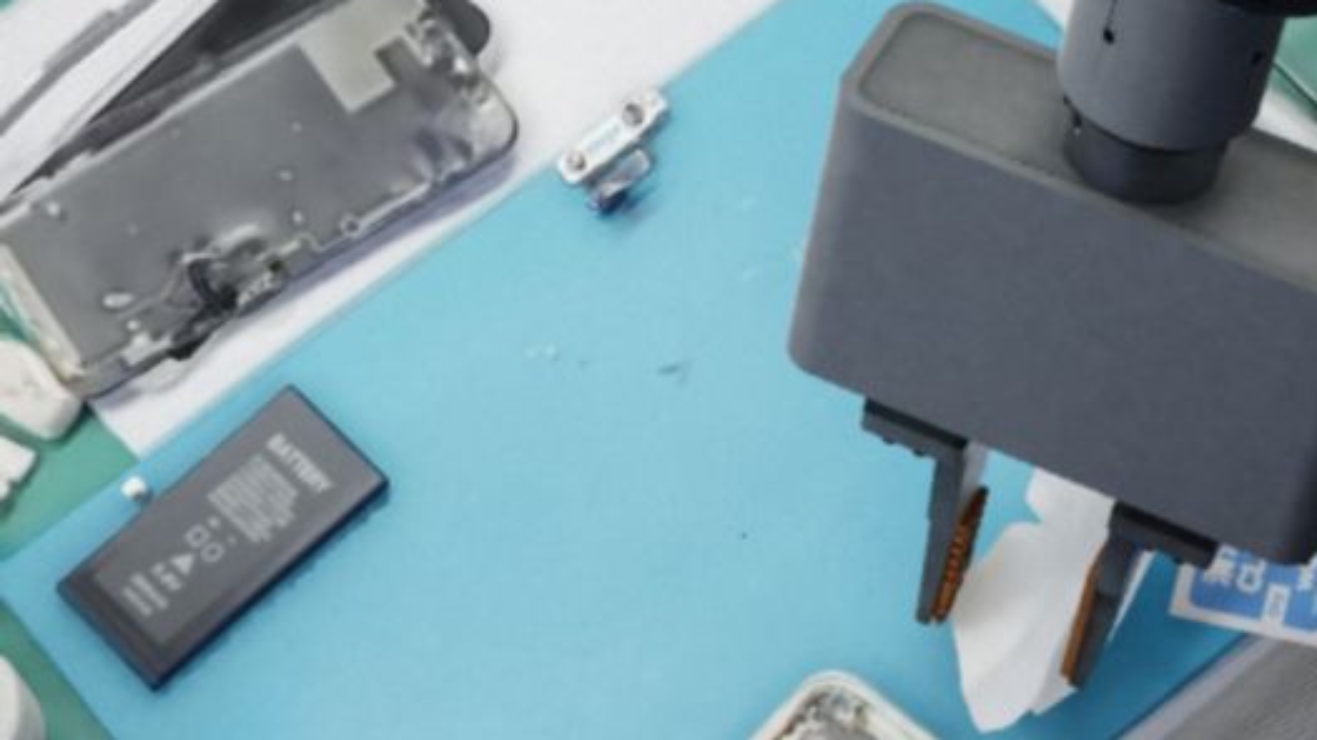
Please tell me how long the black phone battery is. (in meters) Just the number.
0.08
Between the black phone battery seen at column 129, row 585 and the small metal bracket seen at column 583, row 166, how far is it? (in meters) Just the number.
0.17
